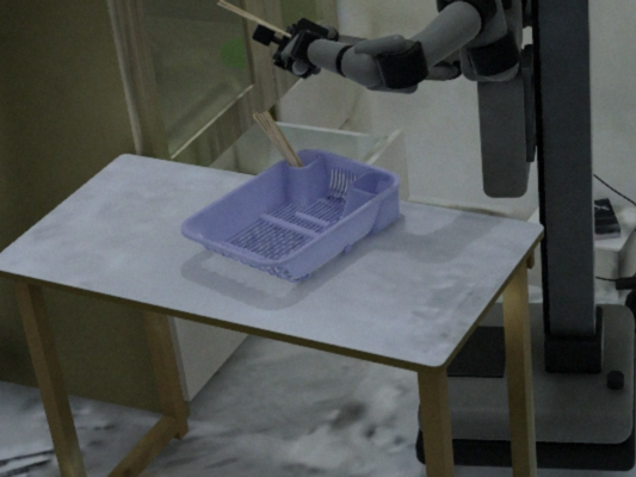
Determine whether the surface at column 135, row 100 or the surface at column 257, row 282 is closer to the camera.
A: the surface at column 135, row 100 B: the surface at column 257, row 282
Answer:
B: the surface at column 257, row 282
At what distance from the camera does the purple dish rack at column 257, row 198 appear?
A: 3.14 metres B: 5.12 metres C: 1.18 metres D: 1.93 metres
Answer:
A: 3.14 metres
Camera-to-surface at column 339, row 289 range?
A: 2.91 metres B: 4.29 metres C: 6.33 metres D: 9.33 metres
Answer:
A: 2.91 metres
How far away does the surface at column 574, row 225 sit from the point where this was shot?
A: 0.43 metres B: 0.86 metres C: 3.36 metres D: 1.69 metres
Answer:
C: 3.36 metres
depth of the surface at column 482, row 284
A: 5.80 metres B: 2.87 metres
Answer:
B: 2.87 metres
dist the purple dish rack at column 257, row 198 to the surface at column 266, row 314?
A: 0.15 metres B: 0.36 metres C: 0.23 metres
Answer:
B: 0.36 metres
